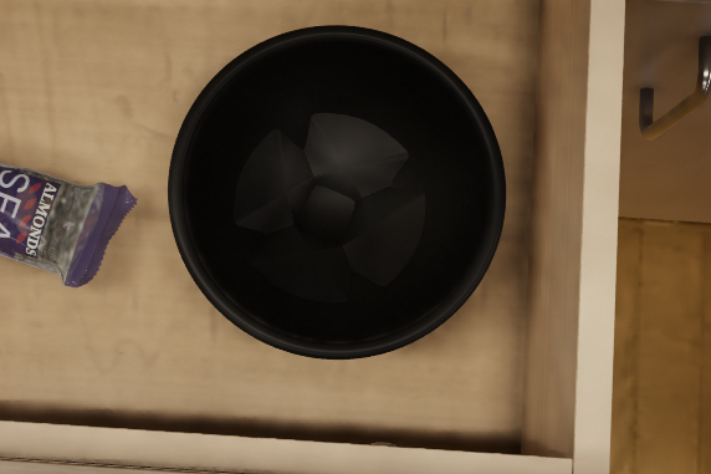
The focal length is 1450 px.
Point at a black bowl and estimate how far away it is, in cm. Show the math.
Pixel: (403, 204)
Edges: (168, 192), (505, 192)
Size in the image = 505 - 168 = 337 px
Real size ≈ 12.3 cm
Depth = focal length × real size / size in the image = 1450 × 12.3 / 337 = 52.9 cm
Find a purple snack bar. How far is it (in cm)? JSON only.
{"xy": [50, 239], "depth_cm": 57.3}
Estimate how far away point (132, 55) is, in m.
0.60
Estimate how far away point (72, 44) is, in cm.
60.1
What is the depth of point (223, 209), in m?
0.57
